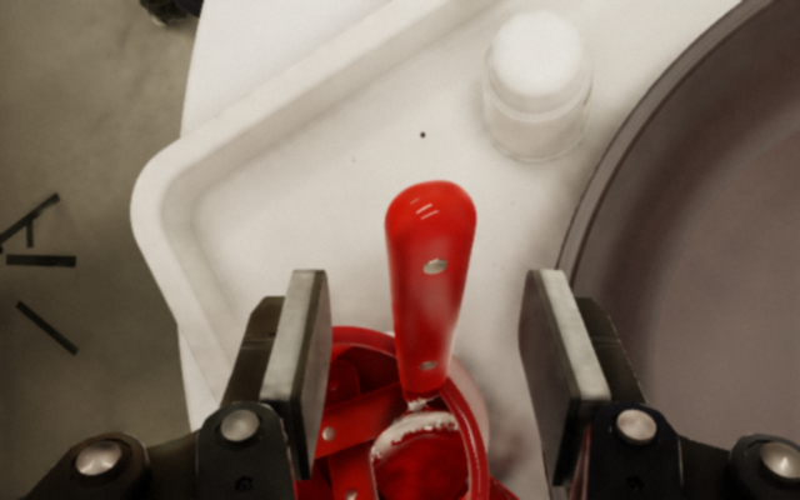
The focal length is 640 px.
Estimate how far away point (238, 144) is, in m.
0.276
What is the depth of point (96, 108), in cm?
116.5
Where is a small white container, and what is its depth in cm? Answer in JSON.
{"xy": [544, 73], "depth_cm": 20.0}
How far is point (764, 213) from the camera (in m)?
0.245
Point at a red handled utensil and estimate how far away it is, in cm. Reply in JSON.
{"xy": [408, 448], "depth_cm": 25.0}
